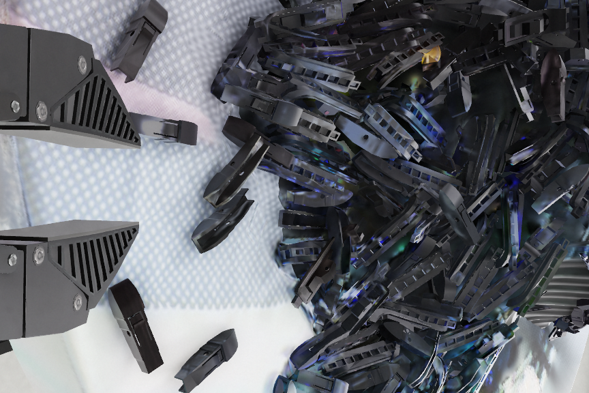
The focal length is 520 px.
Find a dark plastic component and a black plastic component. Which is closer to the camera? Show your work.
Dark plastic component: at (511, 35), depth: about 33.8 cm
Black plastic component: at (127, 57), depth: about 27.0 cm
Depths: 27.0 < 33.8
Answer: black plastic component
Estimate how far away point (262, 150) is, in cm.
33.8
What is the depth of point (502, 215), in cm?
44.5
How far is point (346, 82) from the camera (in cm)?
36.9
